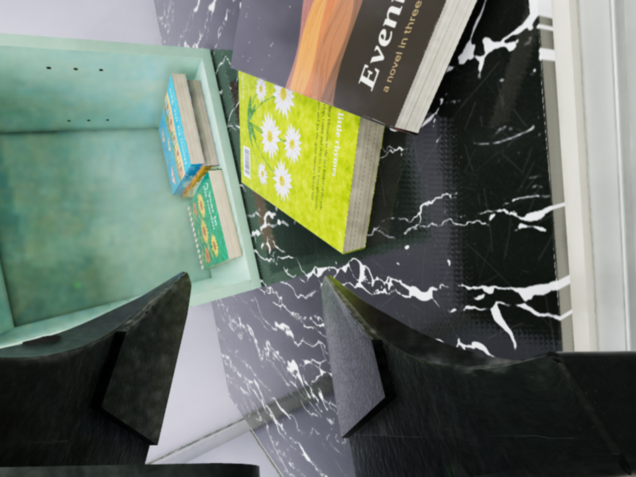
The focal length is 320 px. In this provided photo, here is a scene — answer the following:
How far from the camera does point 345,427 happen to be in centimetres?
10.9

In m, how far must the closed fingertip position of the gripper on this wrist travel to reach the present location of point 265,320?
0.346

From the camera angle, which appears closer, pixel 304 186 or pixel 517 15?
pixel 517 15

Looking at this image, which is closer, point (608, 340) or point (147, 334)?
point (147, 334)

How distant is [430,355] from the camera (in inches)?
2.67

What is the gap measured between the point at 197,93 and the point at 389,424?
1.629ft

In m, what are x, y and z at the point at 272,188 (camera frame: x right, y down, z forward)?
(-0.047, -0.050, 0.318)

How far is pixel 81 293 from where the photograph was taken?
0.522 meters

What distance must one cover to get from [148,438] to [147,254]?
55.5 centimetres

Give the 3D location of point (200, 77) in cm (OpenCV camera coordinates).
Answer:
(-17.5, -23.7, 46.0)

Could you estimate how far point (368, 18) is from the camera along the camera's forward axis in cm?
16.1

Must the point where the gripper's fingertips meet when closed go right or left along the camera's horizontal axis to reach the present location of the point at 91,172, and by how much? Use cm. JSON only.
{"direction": "left", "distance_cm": 38.4}

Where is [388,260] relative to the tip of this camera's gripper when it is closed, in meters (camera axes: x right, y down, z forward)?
(0.078, 0.000, 0.093)

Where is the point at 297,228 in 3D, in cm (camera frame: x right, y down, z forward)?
(-2.4, -1.1, 33.9)

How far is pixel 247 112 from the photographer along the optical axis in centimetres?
33.3

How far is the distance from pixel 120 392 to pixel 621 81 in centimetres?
21.3

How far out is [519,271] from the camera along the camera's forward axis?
0.545 feet

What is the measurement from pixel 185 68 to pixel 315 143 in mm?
332

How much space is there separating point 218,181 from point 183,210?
0.724 feet

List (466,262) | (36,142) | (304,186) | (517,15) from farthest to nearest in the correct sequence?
(36,142) → (304,186) → (466,262) → (517,15)

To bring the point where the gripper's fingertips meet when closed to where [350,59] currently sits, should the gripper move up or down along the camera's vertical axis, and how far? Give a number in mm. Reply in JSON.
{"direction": "up", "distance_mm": 109}

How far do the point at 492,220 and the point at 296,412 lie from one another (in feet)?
1.249

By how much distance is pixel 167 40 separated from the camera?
64.3 cm

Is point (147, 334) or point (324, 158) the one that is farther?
point (324, 158)

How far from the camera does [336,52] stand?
0.179 meters

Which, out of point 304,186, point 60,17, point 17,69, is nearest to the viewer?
point 304,186

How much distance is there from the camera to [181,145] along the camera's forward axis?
0.455m
